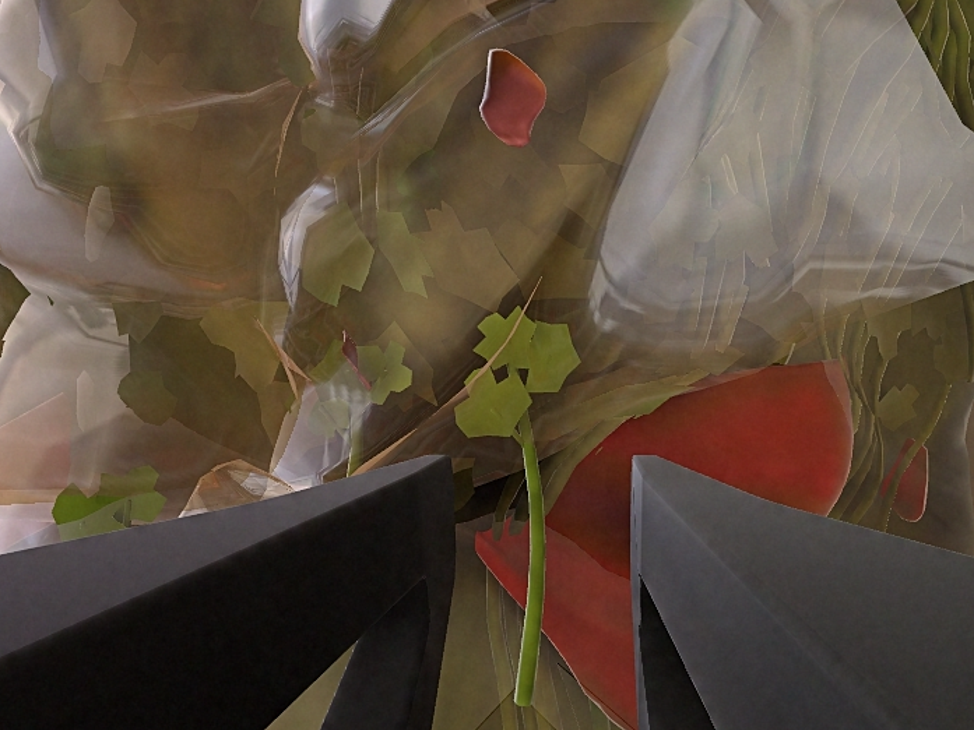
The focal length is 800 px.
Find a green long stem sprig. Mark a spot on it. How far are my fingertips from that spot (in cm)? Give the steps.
Where the fingertips would meet: at (542, 510), depth: about 8.9 cm
Green long stem sprig: at (534, 634), depth: about 10.6 cm
Forward = object depth - fingertip depth = 10.6 - 8.9 = 1.7 cm
Right of the fingertips: about -0.2 cm
Down from the fingertips: about 2.2 cm
Distance = sqrt(forward^2 + right^2 + down^2) = sqrt(1.7^2 + (-0.2)^2 + 2.2^2) = 2.8 cm
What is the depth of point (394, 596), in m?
0.063
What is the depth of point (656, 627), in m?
0.074
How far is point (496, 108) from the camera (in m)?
0.091
